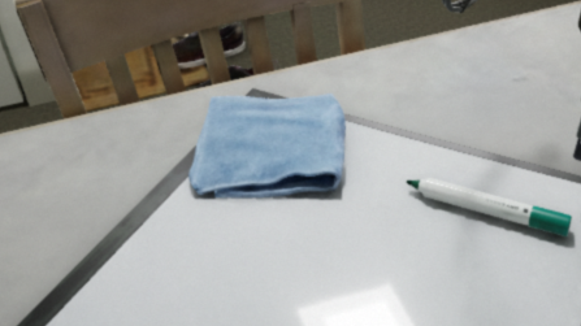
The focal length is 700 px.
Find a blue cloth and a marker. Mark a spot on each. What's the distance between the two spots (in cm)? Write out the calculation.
Blue cloth: at (309, 150), depth ≈ 69.5 cm
Marker: at (465, 199), depth ≈ 64.5 cm
Difference in the image plane ≈ 15.4 cm
Depth difference = 69.5 - 64.5 = 5.0 cm
Distance = √(difference in the image plane² + depth difference²) = √(15.4² + 5.0²) = 16.2 cm
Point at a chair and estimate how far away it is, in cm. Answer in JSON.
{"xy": [96, 13], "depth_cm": 82.7}
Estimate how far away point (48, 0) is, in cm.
79.4
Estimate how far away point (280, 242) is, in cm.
62.5
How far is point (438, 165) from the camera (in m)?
0.706
